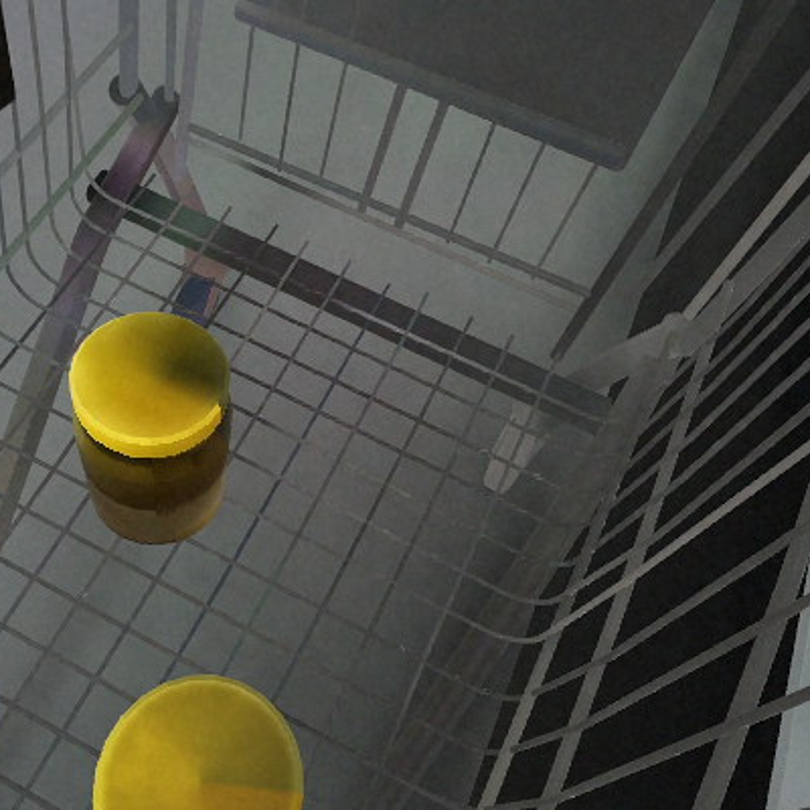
[request] would the jar at [136, 375] be more than 30 mm across
True or false?
[reply] True
[request] Camera distance of the jar at [136, 375]? Tell me briefly.
[reply] The camera sees the jar at [136, 375] at a depth of 301 mm.
[request] Estimate the camera's range to the metal shopping cart at [551, 57]. Tell me briefly.
[reply] The camera sees the metal shopping cart at [551, 57] at a depth of 370 mm.
